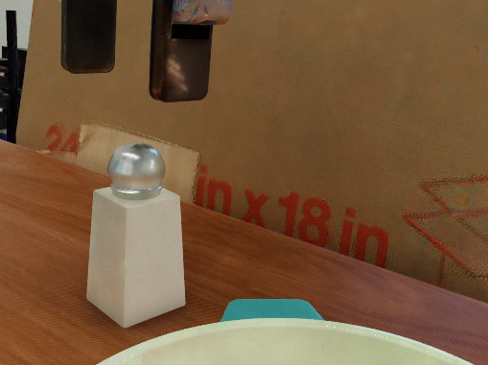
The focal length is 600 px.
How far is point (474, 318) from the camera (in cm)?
29.9
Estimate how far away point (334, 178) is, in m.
0.400
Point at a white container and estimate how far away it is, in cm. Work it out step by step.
Location: (121, 279)
Opposite edges: (135, 142), (135, 323)
Size in the image = 323 - 142 = 181 px
Physical size ≈ 8.2 cm
Distance from the camera = focal length · physical size / size in the image = 600 · 8.2 / 181 = 27.2 cm
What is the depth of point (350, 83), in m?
0.392
